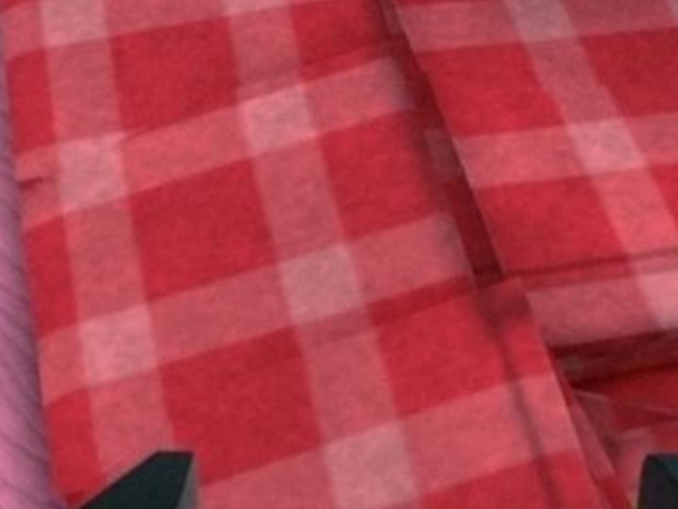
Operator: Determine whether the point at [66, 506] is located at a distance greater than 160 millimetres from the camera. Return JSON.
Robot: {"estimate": true}
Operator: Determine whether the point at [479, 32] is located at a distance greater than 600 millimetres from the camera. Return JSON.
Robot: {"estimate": false}
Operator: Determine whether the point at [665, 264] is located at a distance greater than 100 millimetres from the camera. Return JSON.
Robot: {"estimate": true}
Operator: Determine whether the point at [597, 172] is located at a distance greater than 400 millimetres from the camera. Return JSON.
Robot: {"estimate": false}
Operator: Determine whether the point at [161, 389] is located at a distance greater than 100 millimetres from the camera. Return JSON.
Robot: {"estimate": true}
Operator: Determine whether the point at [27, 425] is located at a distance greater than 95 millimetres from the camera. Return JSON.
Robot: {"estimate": true}
